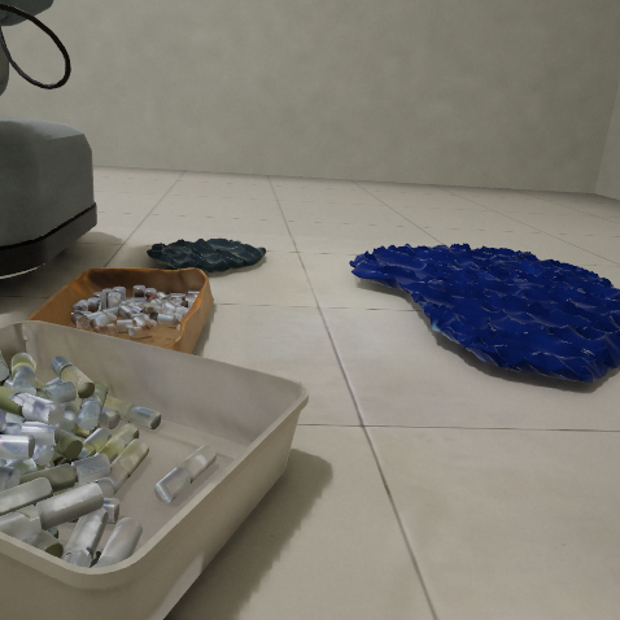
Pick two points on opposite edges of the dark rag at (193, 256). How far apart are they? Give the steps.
Physical span ≈ 24.7 cm
Edges: (149, 256), (264, 256)
Apparent span = 264 - 149 = 115 px
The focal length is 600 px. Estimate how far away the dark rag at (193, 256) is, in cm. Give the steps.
Distance = focal length * physical span / apparent span = 600 * 24.7 / 115 = 128.9 cm
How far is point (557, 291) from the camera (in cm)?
111.8
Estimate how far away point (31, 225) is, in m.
0.95
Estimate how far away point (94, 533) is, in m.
0.42
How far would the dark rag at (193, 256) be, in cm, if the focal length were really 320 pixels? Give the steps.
Distance = focal length * physical span / apparent span = 320 * 24.7 / 115 = 68.7 cm
